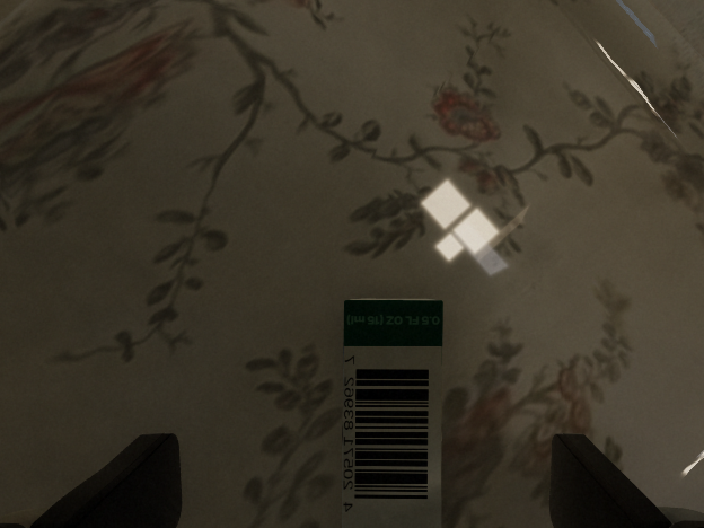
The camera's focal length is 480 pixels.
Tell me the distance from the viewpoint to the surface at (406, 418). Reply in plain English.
10 centimeters, roughly.
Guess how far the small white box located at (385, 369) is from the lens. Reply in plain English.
About 10 centimeters from the camera.
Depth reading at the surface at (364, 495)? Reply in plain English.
10 centimeters from the camera.
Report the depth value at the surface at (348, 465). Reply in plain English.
Around 10 centimeters.
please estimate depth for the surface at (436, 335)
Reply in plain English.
I'd say 10 centimeters.
